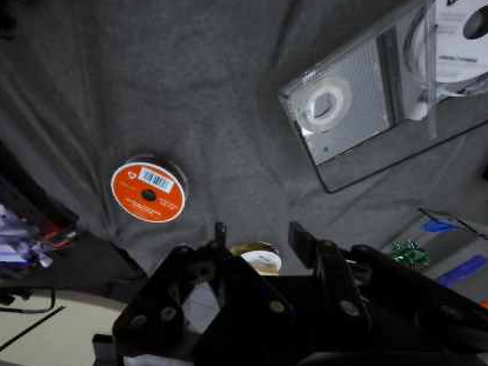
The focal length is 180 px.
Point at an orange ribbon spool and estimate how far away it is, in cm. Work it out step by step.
Position in the image: (131, 192)
Endpoints: (112, 175), (185, 199)
Size in the image = sqrt((185 - 112)^2 + (199 - 175)^2) = 77 px
Actual size: about 9.7 cm
Depth = focal length * actual size / size in the image = 180 * 9.7 / 77 = 22.7 cm
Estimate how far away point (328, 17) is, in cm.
16.6
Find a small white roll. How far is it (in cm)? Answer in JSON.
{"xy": [338, 105], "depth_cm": 18.7}
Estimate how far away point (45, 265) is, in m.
0.36
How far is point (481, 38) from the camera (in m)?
0.15
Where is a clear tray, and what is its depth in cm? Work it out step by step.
Position in the image: (403, 88)
Endpoints: (376, 21), (434, 148)
Size in the image = sqrt((434 - 376)^2 + (148 - 21)^2) = 140 px
Actual size: about 13.3 cm
Depth = focal length * actual size / size in the image = 180 * 13.3 / 140 = 17.1 cm
